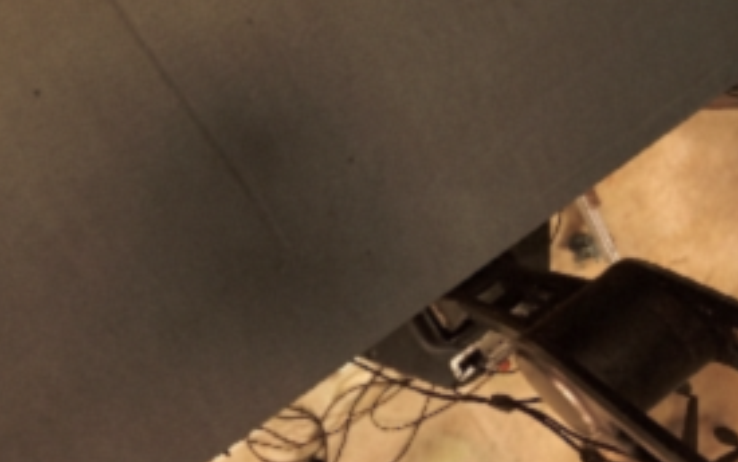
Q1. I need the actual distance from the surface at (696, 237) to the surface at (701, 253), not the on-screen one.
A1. 0.07 metres

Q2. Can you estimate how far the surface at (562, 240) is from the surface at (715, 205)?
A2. 0.63 metres

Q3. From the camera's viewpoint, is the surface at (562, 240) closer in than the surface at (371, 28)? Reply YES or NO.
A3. NO

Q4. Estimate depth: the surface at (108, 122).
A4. 0.15 metres

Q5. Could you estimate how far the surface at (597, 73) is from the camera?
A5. 0.23 metres

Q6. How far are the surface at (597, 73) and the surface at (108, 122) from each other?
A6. 0.24 metres

